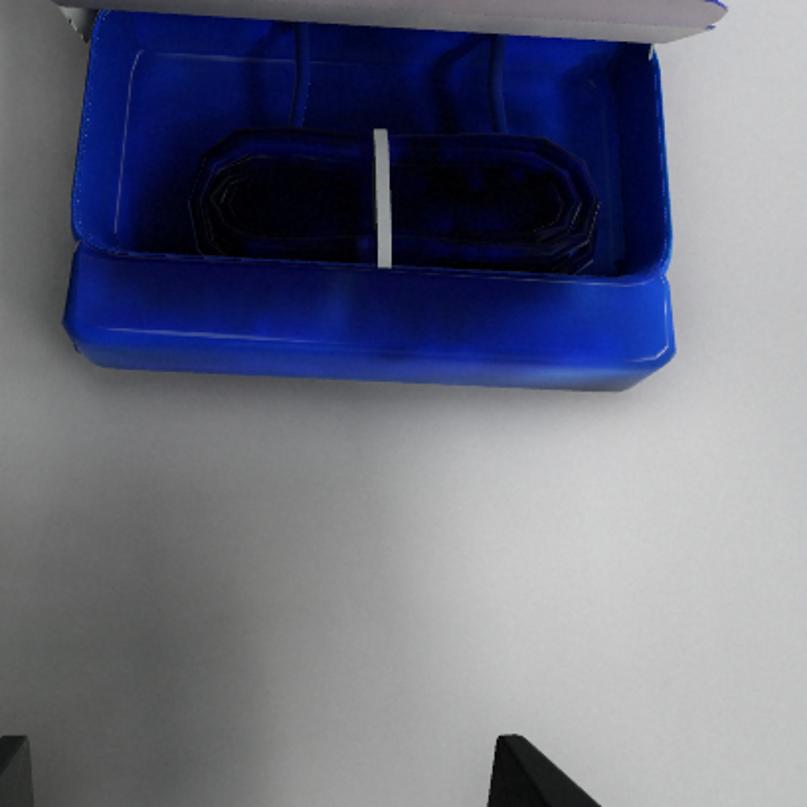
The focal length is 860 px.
1. In the image, to point at the black cable coil at pixel (266,179), up or down for the end effector?
It has to go up to point at the black cable coil at pixel (266,179).
2. How far forward until the jaws are level with the black cable coil at pixel (266,179)? (in m)
Still 0.066m.
3. Compared with the jaws, is the spot at (796,620) on the left or the right?
Pretty sure it's right.
4. What planar nudge makes the fingers point straight at the spot at (590,562)? (in m)
It needs 0.053m to the right and 0.002m up.
5. So how far away from us is the spot at (796,620) in this picture? (in m)
About 0.140m.
6. Along the gripper's pointing direction, would the spot at (590,562) lie beyond a 0.09m advance? Write 1 for yes and 0 for no.
0
